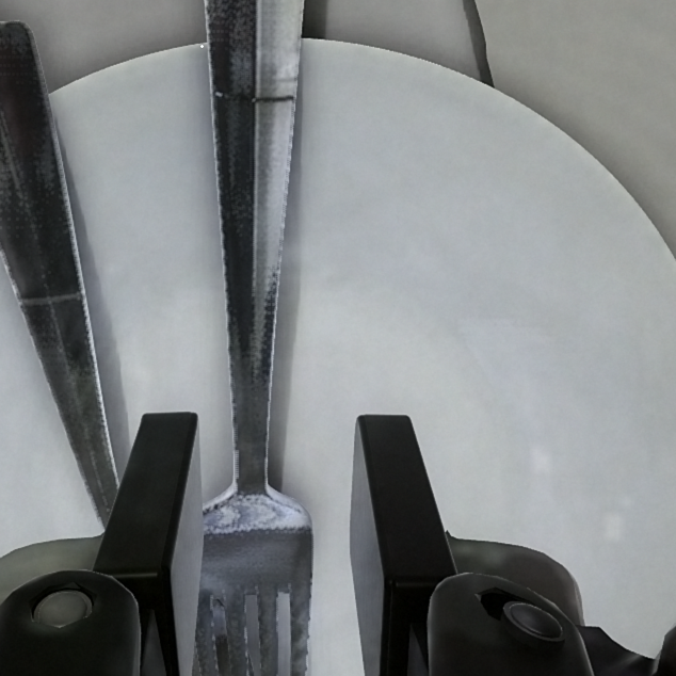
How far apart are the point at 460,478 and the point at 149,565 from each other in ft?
0.371

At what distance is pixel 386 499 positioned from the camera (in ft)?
0.296

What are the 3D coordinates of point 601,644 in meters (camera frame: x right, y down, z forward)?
(0.022, 0.026, 0.074)

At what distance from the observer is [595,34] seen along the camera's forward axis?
162mm

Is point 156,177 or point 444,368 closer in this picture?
point 156,177

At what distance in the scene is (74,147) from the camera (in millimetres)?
146

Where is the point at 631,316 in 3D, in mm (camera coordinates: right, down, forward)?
(52, -4, 162)

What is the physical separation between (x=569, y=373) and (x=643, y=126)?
0.046 metres

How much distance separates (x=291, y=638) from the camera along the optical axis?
0.608ft

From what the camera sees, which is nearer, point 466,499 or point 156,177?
point 156,177

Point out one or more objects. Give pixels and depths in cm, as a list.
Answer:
- silver fork [255, 92]: 13.8 cm
- silver spoon [29, 228]: 14.3 cm

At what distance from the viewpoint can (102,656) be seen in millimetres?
61

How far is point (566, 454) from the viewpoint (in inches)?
6.96

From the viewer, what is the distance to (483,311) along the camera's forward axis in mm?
168

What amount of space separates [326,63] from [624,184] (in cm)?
6.3

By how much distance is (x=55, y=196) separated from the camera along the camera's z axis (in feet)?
0.471

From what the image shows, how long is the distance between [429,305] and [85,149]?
0.226ft

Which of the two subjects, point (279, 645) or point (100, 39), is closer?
point (100, 39)
